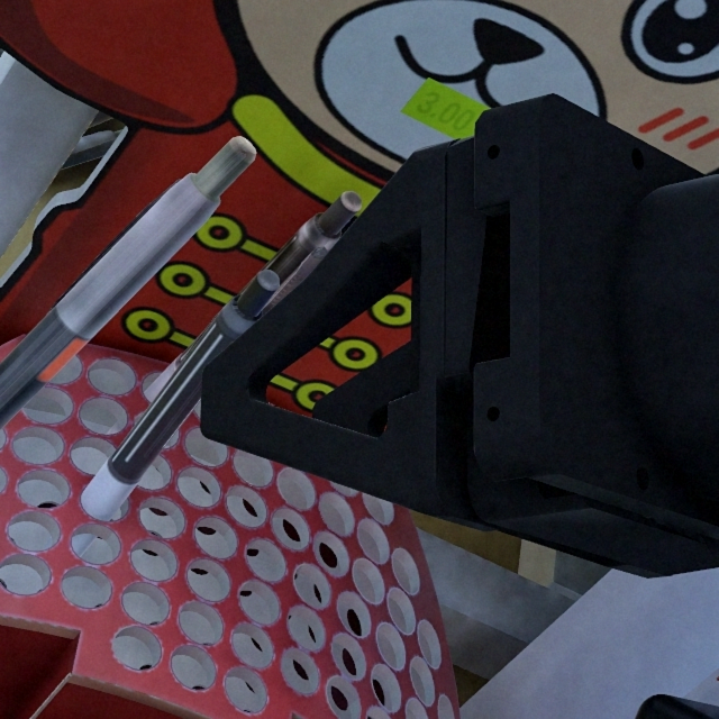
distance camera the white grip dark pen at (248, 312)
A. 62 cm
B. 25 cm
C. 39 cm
A

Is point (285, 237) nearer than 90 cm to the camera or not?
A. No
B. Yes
B

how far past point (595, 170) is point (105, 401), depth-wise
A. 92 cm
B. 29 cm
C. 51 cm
B

